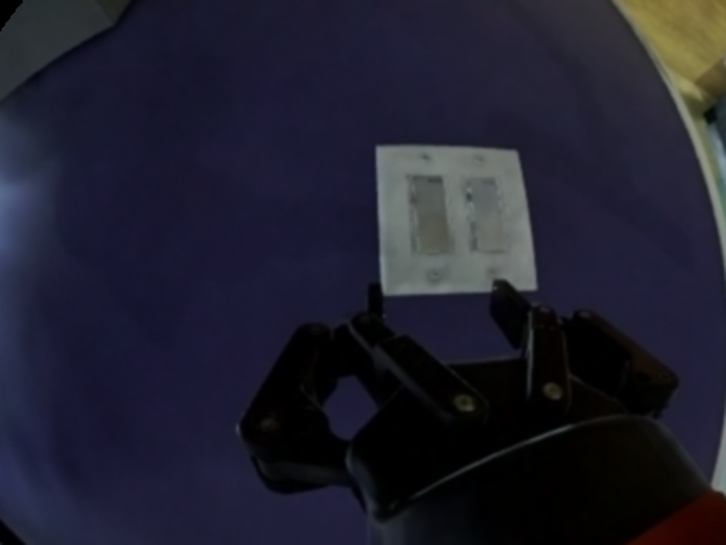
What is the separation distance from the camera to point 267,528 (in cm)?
20.4

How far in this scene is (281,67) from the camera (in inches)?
10.87

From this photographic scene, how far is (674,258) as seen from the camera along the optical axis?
0.774 ft

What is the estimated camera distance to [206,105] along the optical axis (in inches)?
10.67

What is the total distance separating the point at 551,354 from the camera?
0.08 metres

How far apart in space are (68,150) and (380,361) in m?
0.48

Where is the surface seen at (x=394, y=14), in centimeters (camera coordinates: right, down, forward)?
(3.2, -30.7, 28.9)

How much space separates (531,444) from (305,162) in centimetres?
25.9

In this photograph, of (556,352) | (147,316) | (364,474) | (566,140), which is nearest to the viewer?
(364,474)

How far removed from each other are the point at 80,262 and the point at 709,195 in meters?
0.81

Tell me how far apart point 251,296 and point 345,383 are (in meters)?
0.10

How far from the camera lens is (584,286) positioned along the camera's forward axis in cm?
23.3

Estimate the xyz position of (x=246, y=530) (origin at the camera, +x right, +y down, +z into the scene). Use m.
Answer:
(-0.109, 0.227, 0.203)

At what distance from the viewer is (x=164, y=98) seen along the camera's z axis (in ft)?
0.91

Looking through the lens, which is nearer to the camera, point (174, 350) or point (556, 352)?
point (556, 352)

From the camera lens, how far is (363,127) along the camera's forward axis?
0.26 meters

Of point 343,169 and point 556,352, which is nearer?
point 556,352
